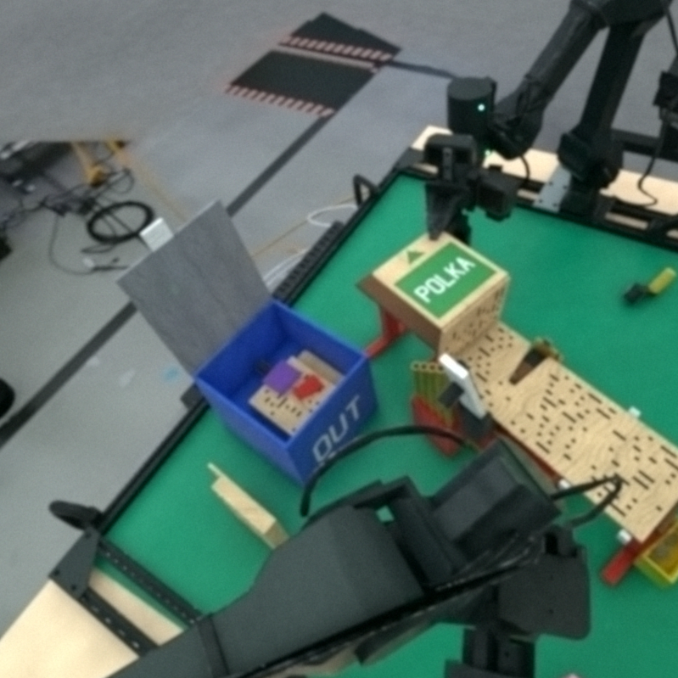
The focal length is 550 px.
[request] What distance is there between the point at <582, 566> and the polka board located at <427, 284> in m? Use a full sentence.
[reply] As the crow flies, the point at <582, 566> to the polka board located at <427, 284> is 0.357 meters.
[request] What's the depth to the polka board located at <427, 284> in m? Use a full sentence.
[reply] Measured from the camera, the polka board located at <427, 284> is 0.646 meters away.
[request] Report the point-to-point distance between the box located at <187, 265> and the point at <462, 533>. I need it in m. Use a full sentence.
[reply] In the real scene, the box located at <187, 265> and the point at <462, 533> are separated by 0.489 meters, point to point.
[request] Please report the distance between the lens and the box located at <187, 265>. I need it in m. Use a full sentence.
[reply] From the lens, the box located at <187, 265> is about 0.683 meters away.
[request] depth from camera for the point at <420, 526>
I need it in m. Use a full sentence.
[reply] The estimated depth of the point at <420, 526> from the camera is 0.322 meters.
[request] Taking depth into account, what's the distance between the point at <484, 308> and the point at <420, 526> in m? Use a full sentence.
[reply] The distance of the point at <484, 308> from the point at <420, 526> is about 0.379 meters.
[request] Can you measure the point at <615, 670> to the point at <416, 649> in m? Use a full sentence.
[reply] distance from the point at <615, 670> to the point at <416, 649> is roughly 0.214 meters
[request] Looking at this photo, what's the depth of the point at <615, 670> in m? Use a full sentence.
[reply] Measured from the camera, the point at <615, 670> is 0.606 meters away.
